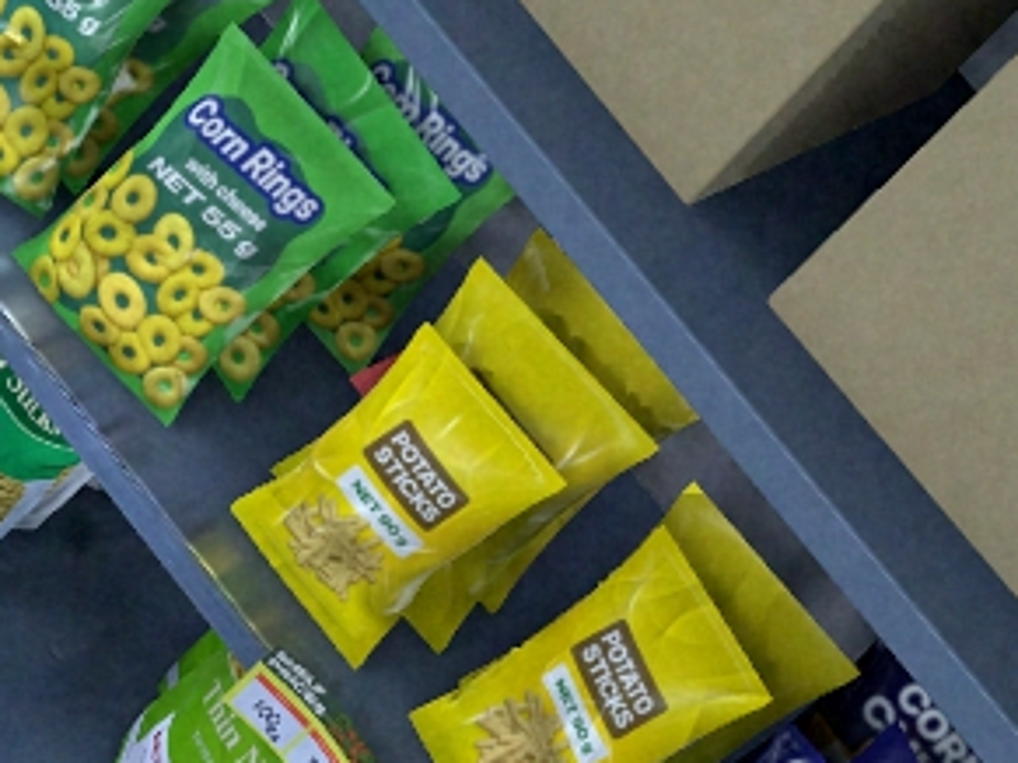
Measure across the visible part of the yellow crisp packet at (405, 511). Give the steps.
True size ≈ 10.5 cm
Edge pixels: (331, 427), (447, 559)
Apparent size = √((447 − 331)² + (559 − 427)²) = 176 px
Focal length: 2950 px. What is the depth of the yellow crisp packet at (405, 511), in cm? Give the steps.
Depth = focal length × true size ÷ apparent size = 2950 × 10.5 ÷ 176 = 176.0 cm
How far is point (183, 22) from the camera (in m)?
1.839
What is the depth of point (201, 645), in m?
2.192
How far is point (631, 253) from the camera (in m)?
1.519
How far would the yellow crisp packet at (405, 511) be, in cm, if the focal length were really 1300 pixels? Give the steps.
Depth = focal length × true size ÷ apparent size = 1300 × 10.5 ÷ 176 = 77.6 cm
